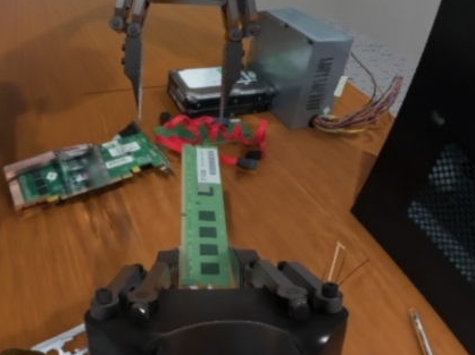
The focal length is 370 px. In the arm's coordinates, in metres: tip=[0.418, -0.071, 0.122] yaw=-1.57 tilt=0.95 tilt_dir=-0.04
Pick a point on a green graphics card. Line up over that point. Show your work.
Green graphics card: at (39, 189)
Going straight down, the gripper lands at: (193, 326)
Error right in the image ~ -0.175 m
Error up in the image ~ 0.141 m
Image right, in the arm's axes = (cos(yaw), sin(yaw)) = (cos(-1.57), sin(-1.57)) = (0.001, -1.000)
Image up, in the arm's axes = (-sin(yaw), cos(yaw)) = (1.000, 0.001)
Move = error right * image right + error up * image up = -0.175 * (0.001, -1.000) + 0.141 * (1.000, 0.001) = (0.141, 0.175) m
Goal = tip + move = (0.418, -0.071) + (0.141, 0.175) = (0.559, 0.104) m
Length of the move = sqrt(0.141**2 + 0.175**2) = 0.225 m
Lined up to begin with (within 0.02 m)? 0.225 >= 0.02, so no
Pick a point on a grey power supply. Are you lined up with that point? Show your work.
Grey power supply: at (293, 66)
Going straight down, the gripper lands at: (193, 326)
Error right in the image ~ 0.146 m
Error up in the image ~ 0.348 m
Image right, in the arm's axes = (cos(yaw), sin(yaw)) = (cos(-1.57), sin(-1.57)) = (0.001, -1.000)
Image up, in the arm's axes = (-sin(yaw), cos(yaw)) = (1.000, 0.001)
Move = error right * image right + error up * image up = 0.146 * (0.001, -1.000) + 0.348 * (1.000, 0.001) = (0.348, -0.146) m
Goal = tip + move = (0.418, -0.071) + (0.348, -0.146) = (0.766, -0.217) m
Length of the move = sqrt(0.348**2 + (-0.146)**2) = 0.377 m
Lined up (within 0.02 m)? 0.377 >= 0.02, so no
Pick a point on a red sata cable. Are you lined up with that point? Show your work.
Red sata cable: at (213, 135)
Going straight down, the gripper lands at: (193, 326)
Error right in the image ~ 0.028 m
Error up in the image ~ 0.261 m
Image right, in the arm's axes = (cos(yaw), sin(yaw)) = (cos(-1.57), sin(-1.57)) = (0.001, -1.000)
Image up, in the arm's axes = (-sin(yaw), cos(yaw)) = (1.000, 0.001)
Move = error right * image right + error up * image up = 0.028 * (0.001, -1.000) + 0.261 * (1.000, 0.001) = (0.261, -0.028) m
Goal = tip + move = (0.418, -0.071) + (0.261, -0.028) = (0.679, -0.099) m
Length of the move = sqrt(0.261**2 + (-0.028)**2) = 0.262 m
Lined up (within 0.02 m)? 0.262 >= 0.02, so no
